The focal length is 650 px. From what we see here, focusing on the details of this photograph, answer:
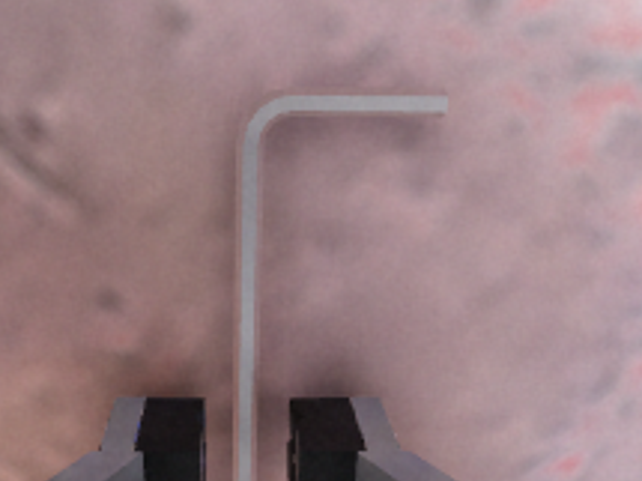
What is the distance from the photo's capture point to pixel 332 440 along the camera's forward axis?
9.3cm

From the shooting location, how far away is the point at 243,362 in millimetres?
105

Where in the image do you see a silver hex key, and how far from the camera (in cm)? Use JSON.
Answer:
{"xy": [288, 103], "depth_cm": 9.4}

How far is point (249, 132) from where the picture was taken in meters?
0.095

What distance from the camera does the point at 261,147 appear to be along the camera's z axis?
0.317 ft

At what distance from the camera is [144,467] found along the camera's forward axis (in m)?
0.088

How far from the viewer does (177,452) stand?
3.45 inches

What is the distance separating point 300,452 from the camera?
0.296 feet
